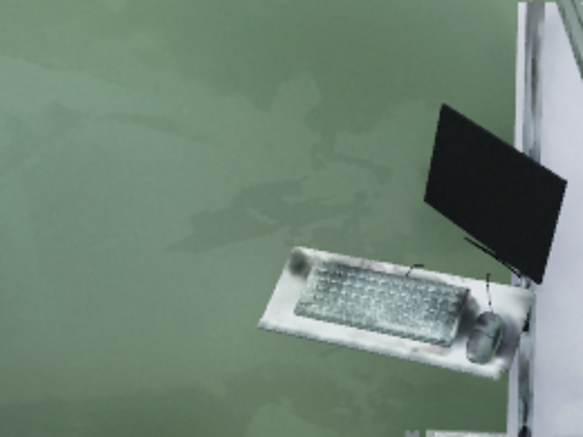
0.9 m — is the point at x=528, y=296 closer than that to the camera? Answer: No.
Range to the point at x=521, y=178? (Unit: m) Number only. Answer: 1.94
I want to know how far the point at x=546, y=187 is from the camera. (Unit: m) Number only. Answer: 1.89
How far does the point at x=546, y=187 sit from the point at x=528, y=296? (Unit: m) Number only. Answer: 0.26
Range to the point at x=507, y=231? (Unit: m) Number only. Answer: 1.99
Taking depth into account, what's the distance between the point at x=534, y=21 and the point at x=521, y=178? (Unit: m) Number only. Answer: 0.27
